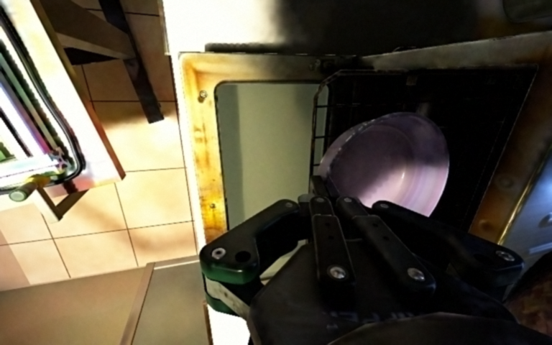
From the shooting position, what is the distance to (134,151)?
114.9 centimetres

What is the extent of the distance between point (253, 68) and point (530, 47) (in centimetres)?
20.2

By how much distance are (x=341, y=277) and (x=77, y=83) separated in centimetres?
52.6

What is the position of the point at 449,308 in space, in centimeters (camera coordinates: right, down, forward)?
(5.4, 4.2, 6.9)

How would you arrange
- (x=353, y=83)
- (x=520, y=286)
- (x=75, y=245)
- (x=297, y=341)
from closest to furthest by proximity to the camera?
(x=297, y=341), (x=520, y=286), (x=353, y=83), (x=75, y=245)

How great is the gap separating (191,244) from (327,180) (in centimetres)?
149.9

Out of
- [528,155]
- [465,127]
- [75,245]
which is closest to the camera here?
[528,155]

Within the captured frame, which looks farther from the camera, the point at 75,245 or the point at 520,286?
the point at 75,245

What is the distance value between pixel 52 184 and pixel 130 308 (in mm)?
1079

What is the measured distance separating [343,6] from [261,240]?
0.335m

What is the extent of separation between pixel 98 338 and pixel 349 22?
4.997 ft

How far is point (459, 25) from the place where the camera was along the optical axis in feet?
1.163

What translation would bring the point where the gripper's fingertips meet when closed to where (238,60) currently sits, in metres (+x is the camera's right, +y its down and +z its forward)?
(-0.071, -0.126, 0.055)

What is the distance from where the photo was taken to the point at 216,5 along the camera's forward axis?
0.262 metres

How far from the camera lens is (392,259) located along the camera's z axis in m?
0.079

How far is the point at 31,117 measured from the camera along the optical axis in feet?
1.189

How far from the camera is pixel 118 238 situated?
1303 millimetres

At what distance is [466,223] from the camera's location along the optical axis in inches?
9.95

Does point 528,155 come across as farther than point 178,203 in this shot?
No

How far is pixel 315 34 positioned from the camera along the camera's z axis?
302mm

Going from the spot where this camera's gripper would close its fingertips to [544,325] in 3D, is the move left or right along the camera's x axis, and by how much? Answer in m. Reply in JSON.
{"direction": "right", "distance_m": 0.137}

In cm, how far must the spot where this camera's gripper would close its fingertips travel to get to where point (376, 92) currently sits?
17.9

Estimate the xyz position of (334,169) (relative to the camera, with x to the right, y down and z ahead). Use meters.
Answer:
(0.051, -0.002, 0.194)

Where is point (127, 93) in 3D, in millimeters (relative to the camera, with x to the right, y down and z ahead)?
(-696, -373, 1046)

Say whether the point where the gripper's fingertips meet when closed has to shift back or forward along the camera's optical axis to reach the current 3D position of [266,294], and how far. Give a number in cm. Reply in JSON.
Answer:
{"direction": "back", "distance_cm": 10.1}

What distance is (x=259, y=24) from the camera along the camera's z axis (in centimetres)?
28.1

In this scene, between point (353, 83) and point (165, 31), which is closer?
point (353, 83)
